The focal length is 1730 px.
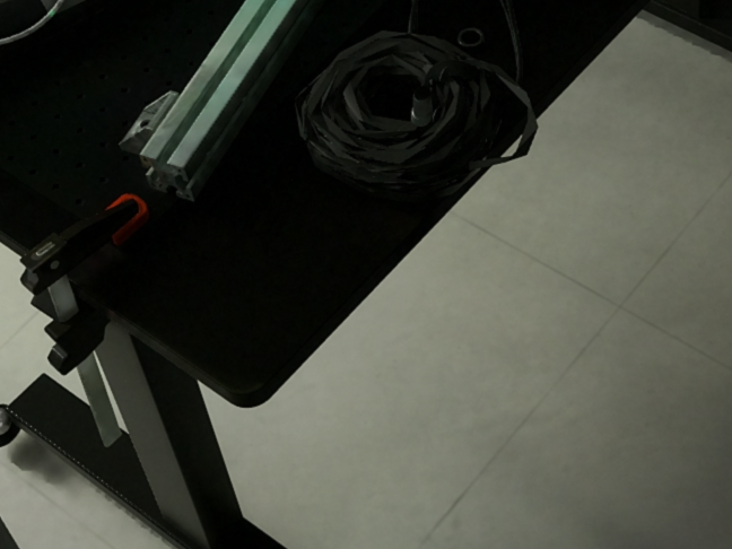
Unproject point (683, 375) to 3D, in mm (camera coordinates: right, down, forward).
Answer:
(374, 119, 2038)

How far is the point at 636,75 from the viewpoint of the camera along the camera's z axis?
7.600 feet

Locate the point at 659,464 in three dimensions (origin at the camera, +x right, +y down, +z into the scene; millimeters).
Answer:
(334, 217, 1974)

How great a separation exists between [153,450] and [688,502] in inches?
24.16

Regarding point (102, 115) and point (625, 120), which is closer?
point (102, 115)

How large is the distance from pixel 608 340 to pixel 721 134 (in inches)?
13.77

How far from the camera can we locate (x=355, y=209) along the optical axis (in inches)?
50.33

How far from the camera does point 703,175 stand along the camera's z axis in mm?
2204

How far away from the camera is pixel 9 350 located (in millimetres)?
2185

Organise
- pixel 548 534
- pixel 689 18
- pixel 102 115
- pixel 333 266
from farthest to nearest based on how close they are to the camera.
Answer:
pixel 689 18 → pixel 548 534 → pixel 102 115 → pixel 333 266

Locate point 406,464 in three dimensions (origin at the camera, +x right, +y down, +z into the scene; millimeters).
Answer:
(47, 221, 2017)

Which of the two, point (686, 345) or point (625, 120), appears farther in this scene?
point (625, 120)

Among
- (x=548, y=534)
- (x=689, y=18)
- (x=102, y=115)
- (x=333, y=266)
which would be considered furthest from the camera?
(x=689, y=18)

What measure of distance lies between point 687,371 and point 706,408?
0.055m

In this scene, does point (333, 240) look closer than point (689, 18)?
Yes

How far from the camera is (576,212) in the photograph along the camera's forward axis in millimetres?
2196

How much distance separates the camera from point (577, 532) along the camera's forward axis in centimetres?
193.8

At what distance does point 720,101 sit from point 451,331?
0.495 metres

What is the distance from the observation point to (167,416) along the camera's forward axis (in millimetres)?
1651

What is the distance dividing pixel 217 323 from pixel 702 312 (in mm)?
996

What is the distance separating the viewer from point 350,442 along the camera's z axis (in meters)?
2.044

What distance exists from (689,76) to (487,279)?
419 mm

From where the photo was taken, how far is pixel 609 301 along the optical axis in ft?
6.928
